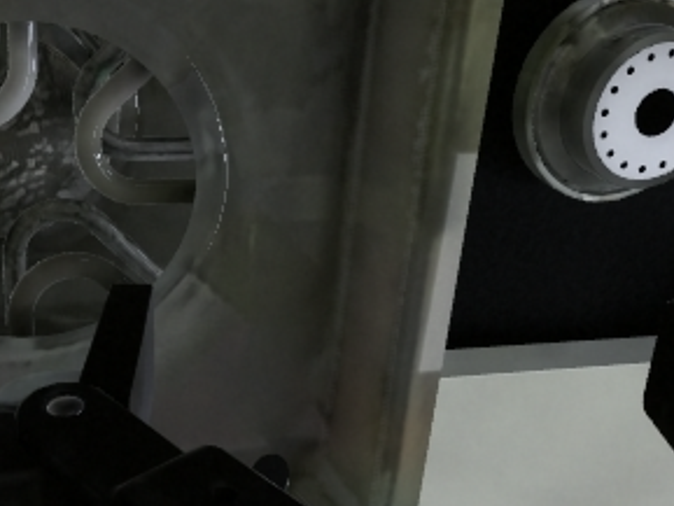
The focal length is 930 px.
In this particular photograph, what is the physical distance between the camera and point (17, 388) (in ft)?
0.402

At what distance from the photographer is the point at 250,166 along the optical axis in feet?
0.768

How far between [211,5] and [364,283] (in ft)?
0.273

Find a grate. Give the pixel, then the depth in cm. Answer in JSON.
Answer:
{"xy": [22, 89], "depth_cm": 21.1}

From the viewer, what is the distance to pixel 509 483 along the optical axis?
16.50 inches

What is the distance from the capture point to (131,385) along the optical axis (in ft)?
0.402

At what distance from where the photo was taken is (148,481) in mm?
92

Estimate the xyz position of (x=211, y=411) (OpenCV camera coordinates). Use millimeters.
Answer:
(-36, 45, 260)

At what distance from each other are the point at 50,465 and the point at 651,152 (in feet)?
0.999

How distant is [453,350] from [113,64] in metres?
0.213

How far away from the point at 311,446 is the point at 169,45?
0.419 ft

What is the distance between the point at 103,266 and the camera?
23.7 centimetres

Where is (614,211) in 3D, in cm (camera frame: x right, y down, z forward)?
(11.7, -1.8, 41.6)

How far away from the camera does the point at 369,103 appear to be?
0.236m

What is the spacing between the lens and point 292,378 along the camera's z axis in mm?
265
